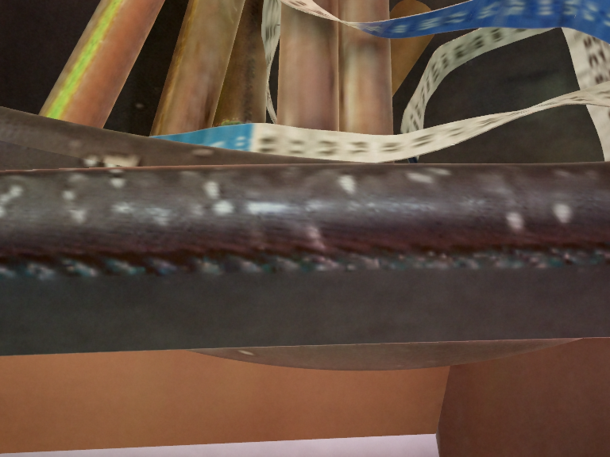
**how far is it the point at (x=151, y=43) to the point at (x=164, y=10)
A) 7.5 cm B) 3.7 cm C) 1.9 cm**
C

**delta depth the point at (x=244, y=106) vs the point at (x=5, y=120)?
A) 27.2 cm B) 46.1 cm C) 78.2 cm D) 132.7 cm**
A

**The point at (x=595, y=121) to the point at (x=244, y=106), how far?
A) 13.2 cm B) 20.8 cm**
A

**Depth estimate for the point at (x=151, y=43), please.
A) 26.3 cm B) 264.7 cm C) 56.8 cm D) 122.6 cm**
C

